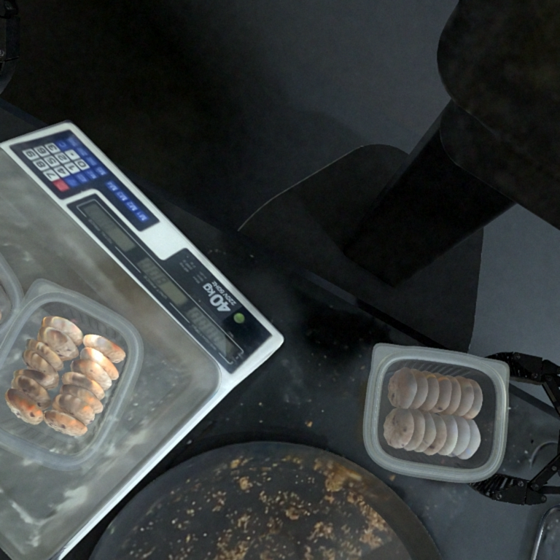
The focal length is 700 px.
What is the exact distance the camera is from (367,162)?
5.181ft

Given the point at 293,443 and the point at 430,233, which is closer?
the point at 293,443

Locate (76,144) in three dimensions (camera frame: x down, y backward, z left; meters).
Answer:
(-0.152, -0.788, 0.230)

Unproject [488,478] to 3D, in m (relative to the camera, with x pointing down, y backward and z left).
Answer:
(0.198, -0.696, -0.208)

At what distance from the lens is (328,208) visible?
1.547 m

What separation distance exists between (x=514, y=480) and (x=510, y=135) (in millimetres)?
381

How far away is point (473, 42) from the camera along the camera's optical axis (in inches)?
16.84

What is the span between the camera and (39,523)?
0.639 metres

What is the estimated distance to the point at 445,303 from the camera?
5.024ft

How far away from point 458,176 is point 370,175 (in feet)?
2.040

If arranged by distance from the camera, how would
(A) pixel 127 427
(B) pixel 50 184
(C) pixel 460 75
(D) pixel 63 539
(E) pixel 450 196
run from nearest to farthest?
1. (C) pixel 460 75
2. (D) pixel 63 539
3. (A) pixel 127 427
4. (B) pixel 50 184
5. (E) pixel 450 196

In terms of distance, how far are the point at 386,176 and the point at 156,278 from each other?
3.123 feet

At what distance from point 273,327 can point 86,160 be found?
0.280m

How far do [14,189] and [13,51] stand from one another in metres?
0.205

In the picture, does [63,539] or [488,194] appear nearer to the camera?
[63,539]

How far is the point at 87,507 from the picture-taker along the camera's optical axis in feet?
2.084

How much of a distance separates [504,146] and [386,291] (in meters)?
0.986

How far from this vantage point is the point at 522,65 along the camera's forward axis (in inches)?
16.09

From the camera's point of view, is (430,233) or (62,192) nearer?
(62,192)

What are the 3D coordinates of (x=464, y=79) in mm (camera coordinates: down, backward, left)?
(-132, -461, -122)

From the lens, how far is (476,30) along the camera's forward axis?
41.9 cm

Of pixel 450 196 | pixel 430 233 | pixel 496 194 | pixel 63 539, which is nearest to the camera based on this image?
pixel 63 539

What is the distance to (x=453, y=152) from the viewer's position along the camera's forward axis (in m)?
0.611
